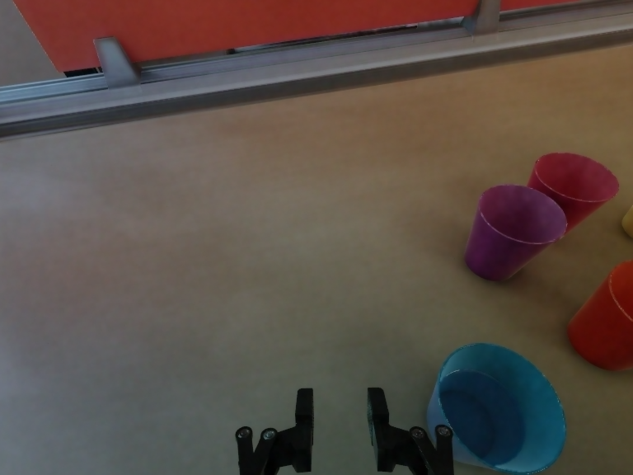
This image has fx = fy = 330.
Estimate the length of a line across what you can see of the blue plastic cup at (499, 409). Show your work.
Physical size ≈ 7.6 cm
Endpoints: (485, 467), (514, 352)
Apparent size = √((514 − 485)² + (467 − 352)²) = 119 px
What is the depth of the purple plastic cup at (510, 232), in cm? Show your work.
Physical size ≈ 7.4 cm
Endpoints: (481, 195), (532, 259)
Apparent size = √((532 − 481)² + (259 − 195)²) = 82 px
Depth = focal length × physical size ÷ apparent size = 330 × 7.4 ÷ 82 = 29.8 cm
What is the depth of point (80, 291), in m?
0.362
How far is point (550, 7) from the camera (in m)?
0.903
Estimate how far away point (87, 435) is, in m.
0.274
